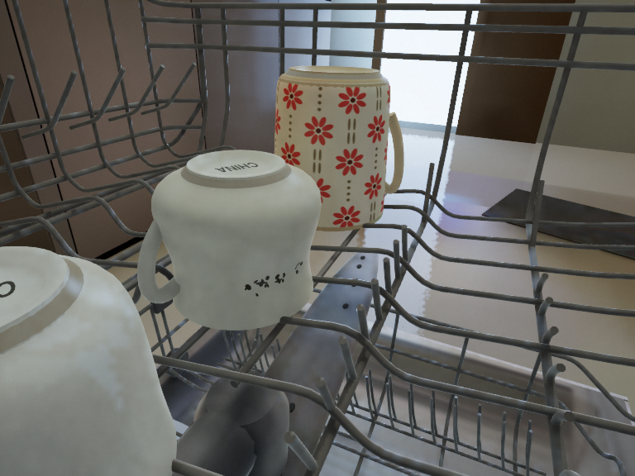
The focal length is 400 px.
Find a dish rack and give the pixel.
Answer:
(528, 437)

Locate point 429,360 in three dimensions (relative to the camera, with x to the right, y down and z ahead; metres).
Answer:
(0.131, 0.143, 0.462)

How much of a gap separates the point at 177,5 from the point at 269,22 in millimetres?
91

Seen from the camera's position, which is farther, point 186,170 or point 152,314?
point 152,314

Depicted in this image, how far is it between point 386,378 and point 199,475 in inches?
16.31

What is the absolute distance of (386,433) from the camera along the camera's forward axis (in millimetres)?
506

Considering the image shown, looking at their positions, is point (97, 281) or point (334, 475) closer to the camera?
point (97, 281)

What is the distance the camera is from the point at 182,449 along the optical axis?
148 mm

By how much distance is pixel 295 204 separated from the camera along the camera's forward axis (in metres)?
0.158

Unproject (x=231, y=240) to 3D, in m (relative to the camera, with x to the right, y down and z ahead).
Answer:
(-0.032, 0.001, 0.148)

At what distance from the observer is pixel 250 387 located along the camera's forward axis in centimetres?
17.5

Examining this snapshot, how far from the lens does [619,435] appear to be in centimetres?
46.2

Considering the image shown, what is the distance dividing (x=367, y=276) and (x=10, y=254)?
26.9 centimetres

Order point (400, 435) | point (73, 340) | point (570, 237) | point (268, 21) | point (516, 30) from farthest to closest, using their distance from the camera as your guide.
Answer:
point (570, 237), point (400, 435), point (268, 21), point (516, 30), point (73, 340)

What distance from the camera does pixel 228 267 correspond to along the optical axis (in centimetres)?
15.6

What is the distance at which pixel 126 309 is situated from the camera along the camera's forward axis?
9.8cm

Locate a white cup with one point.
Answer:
[254,249]

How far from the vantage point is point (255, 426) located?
161 mm

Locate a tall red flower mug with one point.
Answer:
[327, 136]

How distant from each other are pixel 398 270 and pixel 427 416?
15.47 inches
